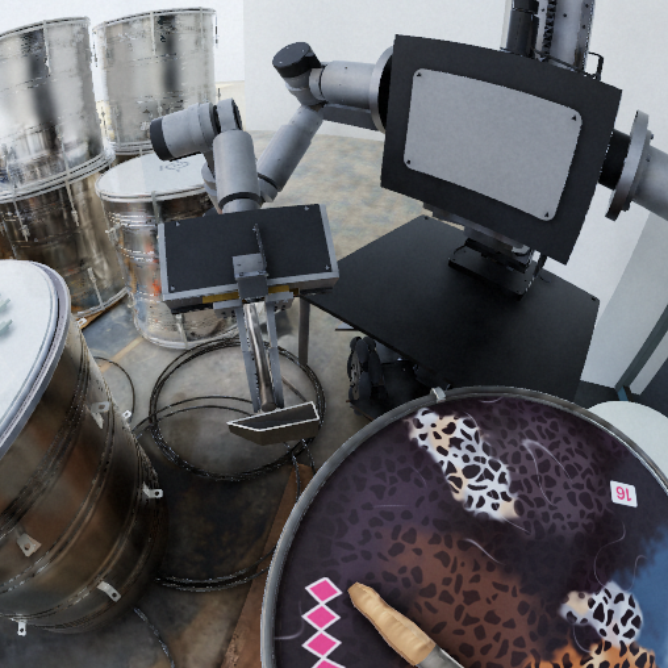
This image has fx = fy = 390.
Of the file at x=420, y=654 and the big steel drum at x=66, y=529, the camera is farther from the big steel drum.
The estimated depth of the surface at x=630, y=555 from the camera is 23.6 cm.
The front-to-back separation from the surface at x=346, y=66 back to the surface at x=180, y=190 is 20.7 cm.
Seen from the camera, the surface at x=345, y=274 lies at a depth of 73.5 cm.
